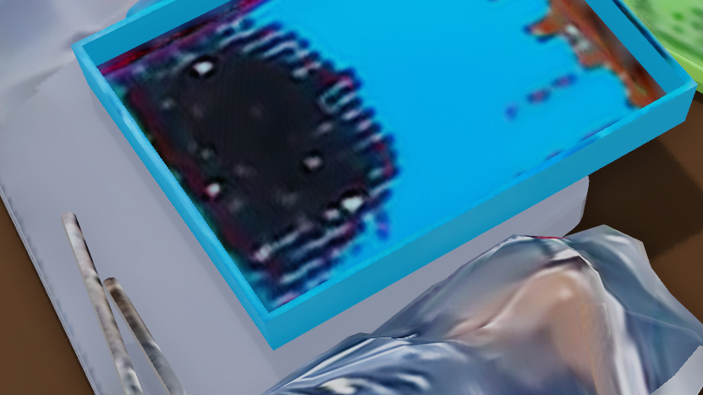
Give the depth of the blue tray at <486, 112> relative to the camera. Measure in inches.
=> 15.6
what depth is the surface at <156, 228> at
Measure in inches.
=> 15.4
the depth at the metal tweezers at <130, 376>? Measure in inches.
=> 13.4
Give the 3D distance separating the metal tweezers at <130, 376> and the surface at <296, 243>. Measure in inches.
=> 2.2
what depth is the surface at <118, 305> at
Measure in inches.
=> 14.1
Quick one: depth of the surface at <210, 341>? Measure in inches.
=> 14.8
Kindly provide the distance between the blue tray at <486, 112> and the surface at <156, 228>. Measure in inches.
=> 3.0
